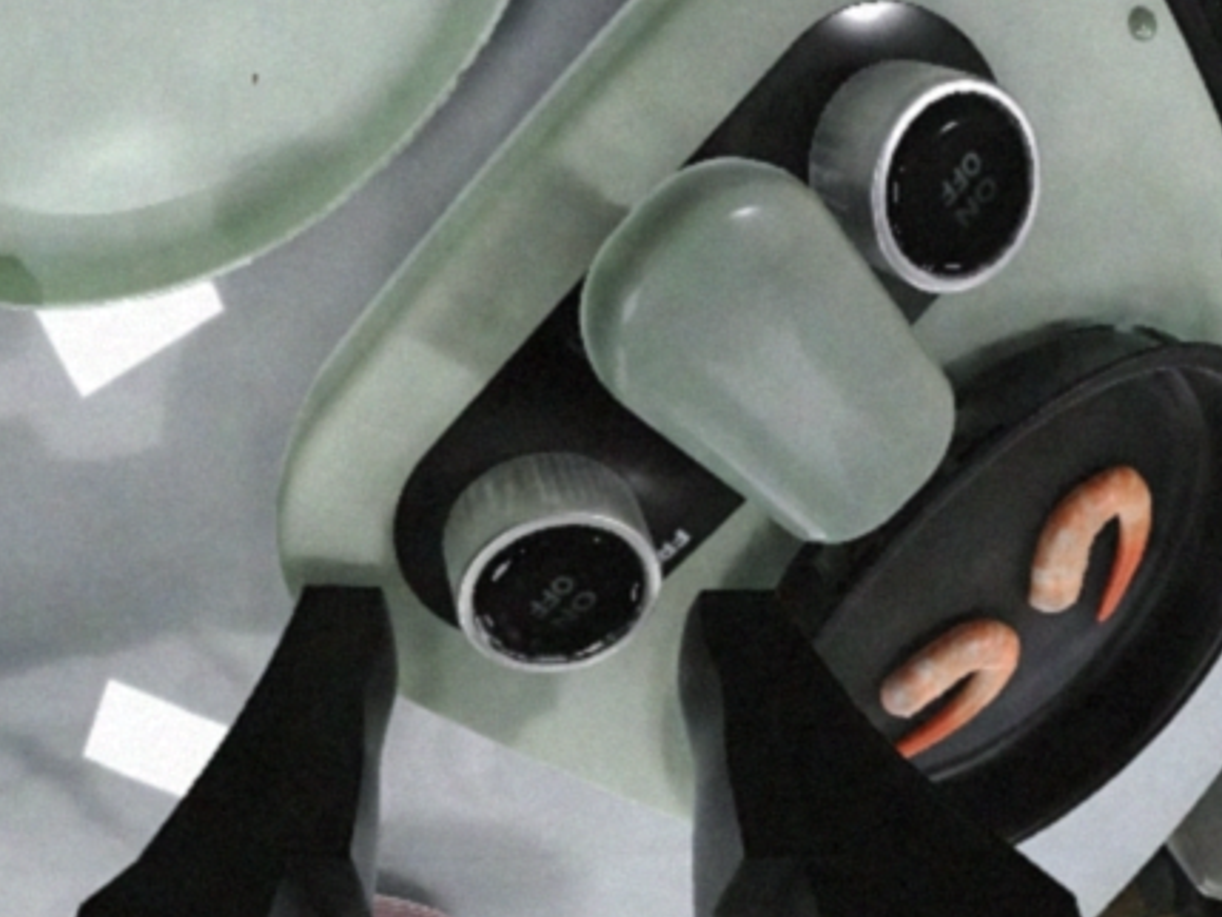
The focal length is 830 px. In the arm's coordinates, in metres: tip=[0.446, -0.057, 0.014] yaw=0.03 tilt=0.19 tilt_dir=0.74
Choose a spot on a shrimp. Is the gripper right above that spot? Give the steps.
Shrimp: at (1055, 542)
Spot straight below the gripper: (524, 586)
Gap right in the picture ~ 0.128 m
Gap up in the picture ~ -0.015 m (measured parallel to the ground, though from here the point appears above the landing spot)
Picture right, in the arm's axes = (cos(yaw), sin(yaw)) = (cos(0.03), sin(0.03)) = (1.000, 0.030)
Picture up, in the arm's axes = (-sin(yaw), cos(yaw)) = (-0.030, 1.000)
Move = gap right * picture right + gap up * picture up = 0.128 * (1.000, 0.030) + (-0.015) * (-0.030, 1.000) = (0.128, -0.011) m
Goal = tip + move = (0.446, -0.057) + (0.128, -0.011) = (0.574, -0.068) m
Distance to move = sqrt(0.128**2 + (-0.011)**2) = 0.128 m
Lined up (within 0.02 m)? 0.128 >= 0.02, so no
